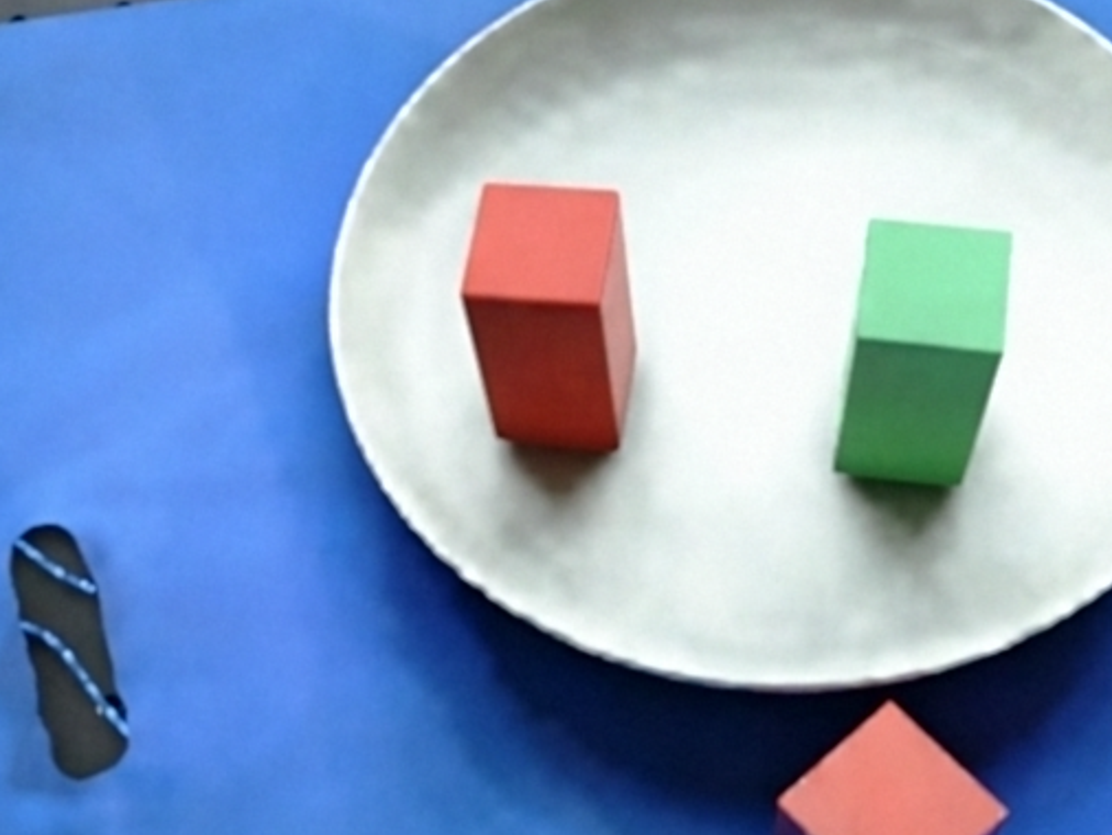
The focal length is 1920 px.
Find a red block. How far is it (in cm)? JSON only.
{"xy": [583, 365], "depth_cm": 40.0}
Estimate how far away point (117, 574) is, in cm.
43.4
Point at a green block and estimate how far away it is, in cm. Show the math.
Position in the image: (906, 429)
Edges: (846, 343), (1001, 361)
Size in pixels = √((1001 - 846)² + (361 - 343)²) = 156 px
Actual size ≈ 3.3 cm
Depth = focal length · actual size / size in pixels = 1920 · 3.3 / 156 = 40.6 cm
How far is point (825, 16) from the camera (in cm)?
47.3
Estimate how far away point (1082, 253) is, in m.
0.44
